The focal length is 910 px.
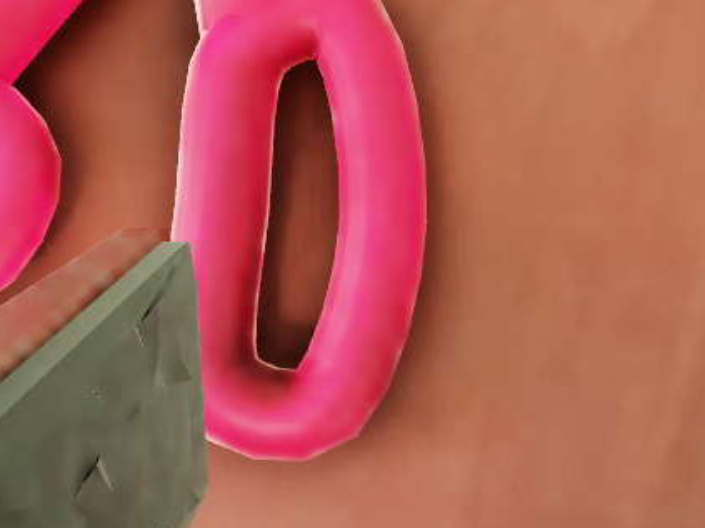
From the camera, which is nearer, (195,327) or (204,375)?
(195,327)

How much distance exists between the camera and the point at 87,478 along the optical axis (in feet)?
0.190

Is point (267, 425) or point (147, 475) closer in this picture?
point (147, 475)

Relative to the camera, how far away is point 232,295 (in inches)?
5.13

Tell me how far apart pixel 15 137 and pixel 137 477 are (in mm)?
84

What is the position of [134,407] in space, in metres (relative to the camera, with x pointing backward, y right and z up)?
(-0.066, -0.015, -0.010)

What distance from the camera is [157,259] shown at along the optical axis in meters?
0.074

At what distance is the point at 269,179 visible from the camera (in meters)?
0.136

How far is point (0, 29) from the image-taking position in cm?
13.8

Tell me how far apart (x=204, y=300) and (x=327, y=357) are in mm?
19

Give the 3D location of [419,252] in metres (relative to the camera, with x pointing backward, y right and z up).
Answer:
(-0.132, 0.010, 0.002)

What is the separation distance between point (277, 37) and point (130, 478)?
83 millimetres

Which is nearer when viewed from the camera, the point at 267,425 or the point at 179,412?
the point at 179,412

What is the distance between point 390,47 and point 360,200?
0.076 ft

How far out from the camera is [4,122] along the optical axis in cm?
13.6

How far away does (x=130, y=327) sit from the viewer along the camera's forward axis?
2.55 inches

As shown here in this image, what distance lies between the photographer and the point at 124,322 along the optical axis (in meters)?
0.064
